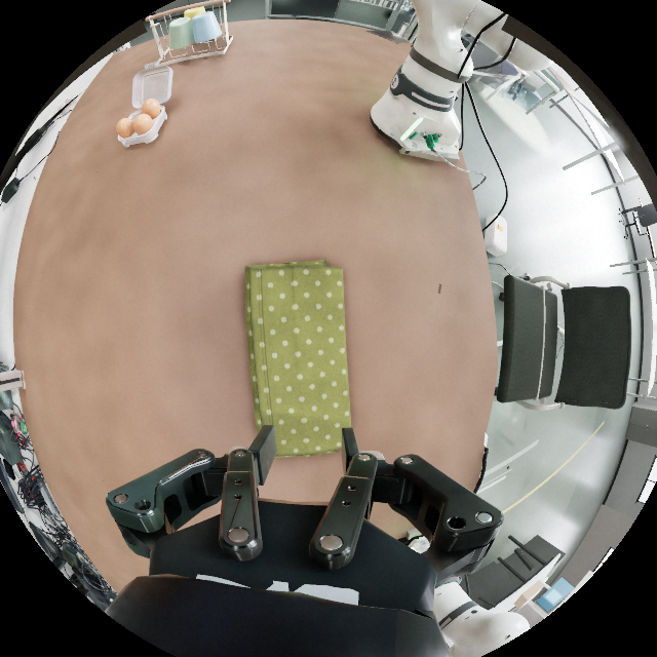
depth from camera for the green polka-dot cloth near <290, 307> ~37.5 centimeters.
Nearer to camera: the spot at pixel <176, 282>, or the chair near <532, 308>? The spot at pixel <176, 282>.
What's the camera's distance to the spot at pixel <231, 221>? ~37.5 centimeters.
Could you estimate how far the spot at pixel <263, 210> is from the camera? ~38.5 centimeters.
